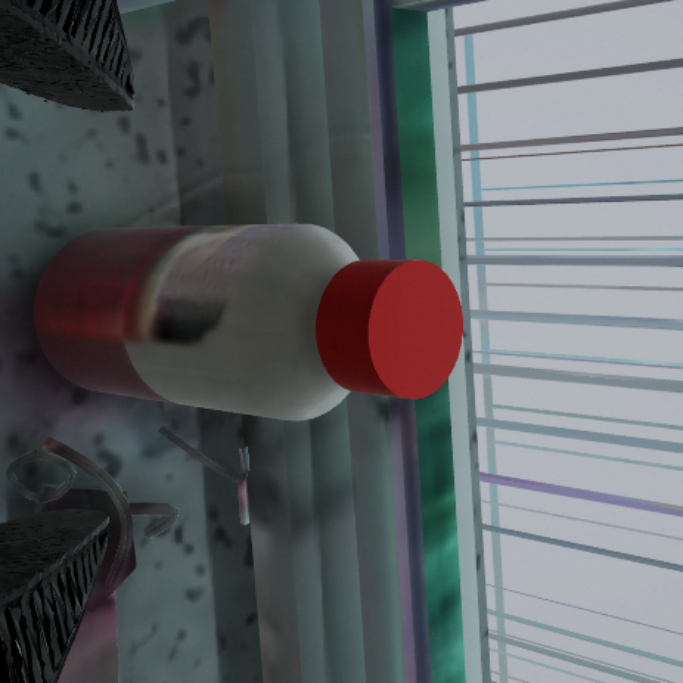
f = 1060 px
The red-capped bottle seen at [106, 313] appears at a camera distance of 28 cm.
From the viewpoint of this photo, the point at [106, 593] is 31 cm away.
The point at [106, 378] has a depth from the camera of 29 cm.
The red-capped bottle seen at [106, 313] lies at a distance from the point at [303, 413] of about 6 cm.
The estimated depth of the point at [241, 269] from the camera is 24 cm.
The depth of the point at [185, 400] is 27 cm.
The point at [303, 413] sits 26 cm from the camera.
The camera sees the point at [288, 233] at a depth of 25 cm.
